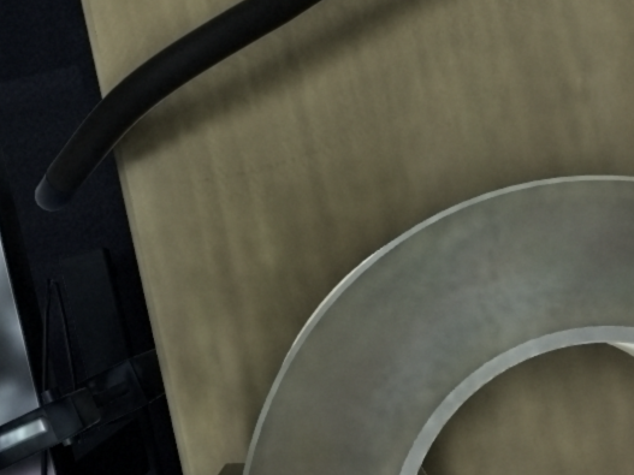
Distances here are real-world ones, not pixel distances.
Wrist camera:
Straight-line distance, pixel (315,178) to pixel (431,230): two inches.
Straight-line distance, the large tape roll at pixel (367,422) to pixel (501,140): three inches.
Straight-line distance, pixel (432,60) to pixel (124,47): three inches.
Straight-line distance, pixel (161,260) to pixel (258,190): one inch.
